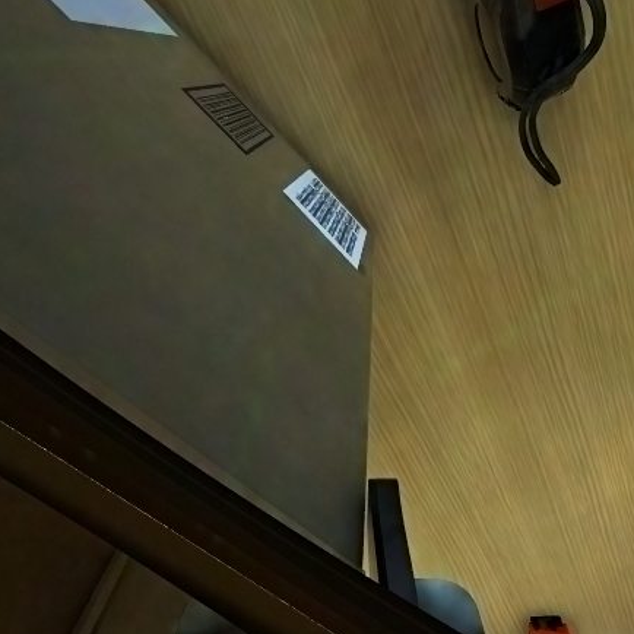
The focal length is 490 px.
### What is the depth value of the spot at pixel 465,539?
45 cm.

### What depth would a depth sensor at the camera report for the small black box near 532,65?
22 cm.

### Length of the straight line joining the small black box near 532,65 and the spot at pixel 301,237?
13 cm.

